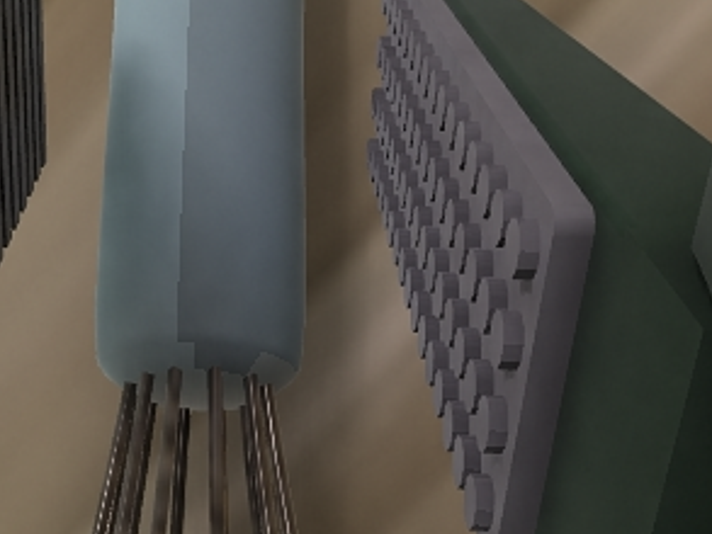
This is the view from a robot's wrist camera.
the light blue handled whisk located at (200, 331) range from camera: 0.113m
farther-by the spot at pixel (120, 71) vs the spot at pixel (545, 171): 0.066m
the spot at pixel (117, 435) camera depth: 0.116m
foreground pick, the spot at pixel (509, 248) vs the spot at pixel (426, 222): the spot at pixel (509, 248)
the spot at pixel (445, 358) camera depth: 0.080m
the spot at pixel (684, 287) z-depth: 0.048m
